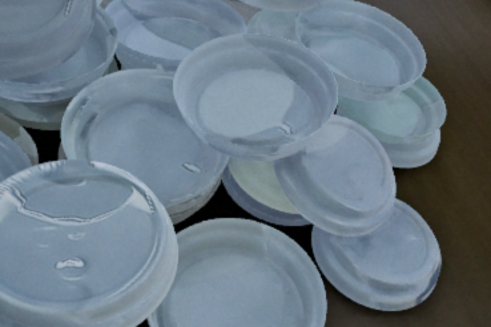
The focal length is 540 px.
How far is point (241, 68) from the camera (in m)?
0.331
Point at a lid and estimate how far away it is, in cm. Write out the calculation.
Location: (258, 73)
Edges: (174, 97), (337, 97)
Size in the image = 337 - 174 = 163 px
Actual size: about 9.0 cm
Distance from the camera = focal length * actual size / size in the image = 540 * 9.0 / 163 = 29.8 cm
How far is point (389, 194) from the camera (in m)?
0.315
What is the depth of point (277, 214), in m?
0.325
